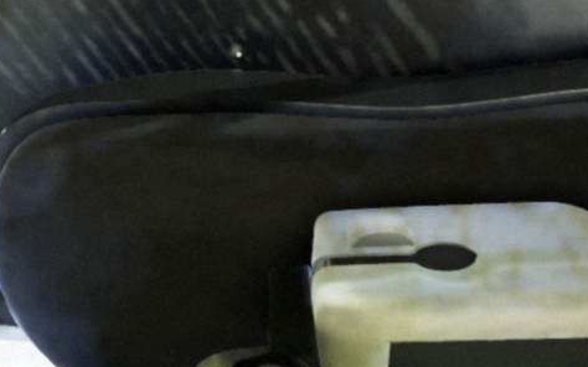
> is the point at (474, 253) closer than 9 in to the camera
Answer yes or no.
Yes
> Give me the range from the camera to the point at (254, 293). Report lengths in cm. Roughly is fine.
Approximately 17 cm.
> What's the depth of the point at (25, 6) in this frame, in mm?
Somewhere near 190 mm.
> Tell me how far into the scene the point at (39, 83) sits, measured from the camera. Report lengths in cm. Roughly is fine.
It's 20 cm away.
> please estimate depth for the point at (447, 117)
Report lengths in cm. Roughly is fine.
The point at (447, 117) sits about 18 cm away.
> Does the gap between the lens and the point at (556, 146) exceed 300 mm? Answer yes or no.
No
